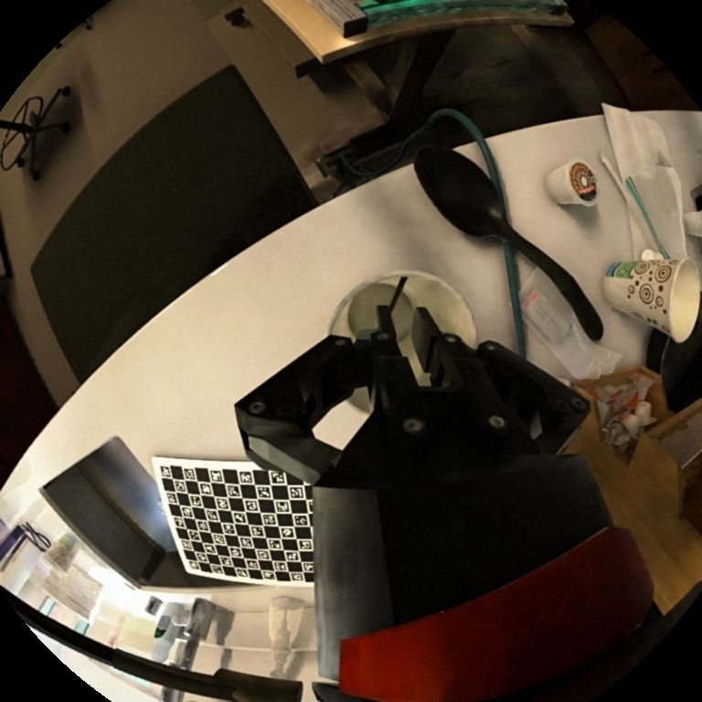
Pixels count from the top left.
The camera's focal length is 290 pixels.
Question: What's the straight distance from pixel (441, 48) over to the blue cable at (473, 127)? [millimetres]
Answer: 514 mm

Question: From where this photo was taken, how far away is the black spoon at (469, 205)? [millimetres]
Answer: 232 mm

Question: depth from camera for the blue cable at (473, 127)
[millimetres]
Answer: 207 mm

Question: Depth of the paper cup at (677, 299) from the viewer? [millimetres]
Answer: 180 mm

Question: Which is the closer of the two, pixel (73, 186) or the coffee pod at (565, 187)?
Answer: the coffee pod at (565, 187)

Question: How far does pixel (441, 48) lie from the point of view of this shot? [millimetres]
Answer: 386 mm

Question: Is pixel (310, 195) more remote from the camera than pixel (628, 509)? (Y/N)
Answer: Y

